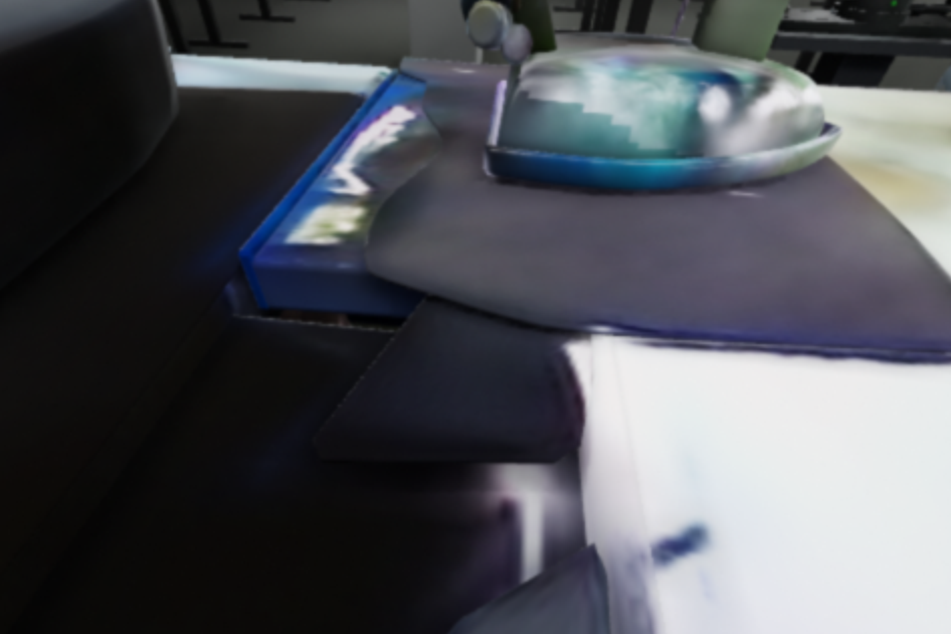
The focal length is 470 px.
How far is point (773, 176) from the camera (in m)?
0.272
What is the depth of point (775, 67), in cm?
25.9
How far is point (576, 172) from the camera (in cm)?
25.3
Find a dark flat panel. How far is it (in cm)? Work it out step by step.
Pixel: (443, 379)
Edges: (362, 378), (592, 380)
Size in pixels = √((592 - 362)² + (380 - 378)²) = 230 px
True size ≈ 8.6 cm
Depth = focal length · true size / size in pixels = 470 · 8.6 / 230 = 17.6 cm
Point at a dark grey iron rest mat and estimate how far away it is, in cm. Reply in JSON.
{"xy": [688, 264], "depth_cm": 21.7}
